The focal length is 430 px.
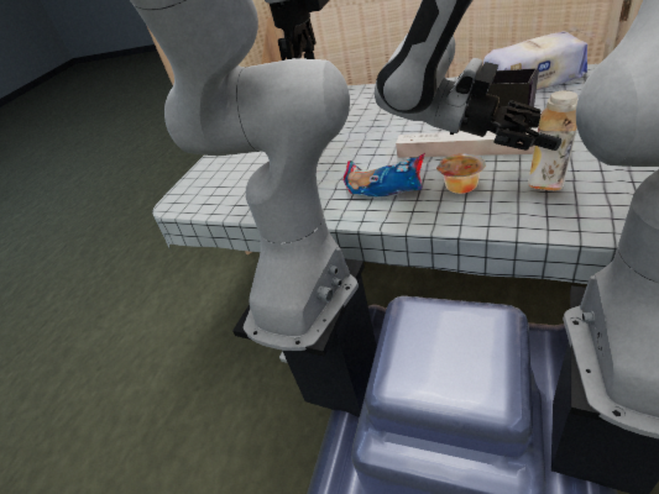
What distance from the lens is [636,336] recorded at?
50.3 centimetres

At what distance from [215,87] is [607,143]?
1.290 ft

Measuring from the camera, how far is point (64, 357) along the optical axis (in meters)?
1.788

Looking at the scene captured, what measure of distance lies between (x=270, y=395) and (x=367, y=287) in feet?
1.879

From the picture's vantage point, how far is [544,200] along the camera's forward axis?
2.771 feet

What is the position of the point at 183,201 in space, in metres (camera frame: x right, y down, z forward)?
(-0.383, -0.119, 1.120)

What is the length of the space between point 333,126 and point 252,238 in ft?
1.712

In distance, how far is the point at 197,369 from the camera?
160.6 cm

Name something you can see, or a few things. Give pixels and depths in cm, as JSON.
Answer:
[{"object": "blue snack bag", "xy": [371, 179], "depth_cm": 93.7}, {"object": "orange fruit jelly cup", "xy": [464, 173], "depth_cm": 87.2}, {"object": "drink bottle", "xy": [553, 168], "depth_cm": 80.3}]

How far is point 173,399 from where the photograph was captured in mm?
1528

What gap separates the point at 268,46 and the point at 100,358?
4.734ft

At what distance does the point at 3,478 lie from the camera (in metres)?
1.419

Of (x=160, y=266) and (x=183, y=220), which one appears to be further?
(x=160, y=266)

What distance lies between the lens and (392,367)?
60.4cm

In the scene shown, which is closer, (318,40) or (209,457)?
(209,457)

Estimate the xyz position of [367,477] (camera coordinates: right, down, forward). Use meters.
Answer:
(0.053, 0.320, 0.605)

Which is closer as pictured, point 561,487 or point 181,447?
point 561,487

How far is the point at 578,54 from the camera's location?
1.134 metres
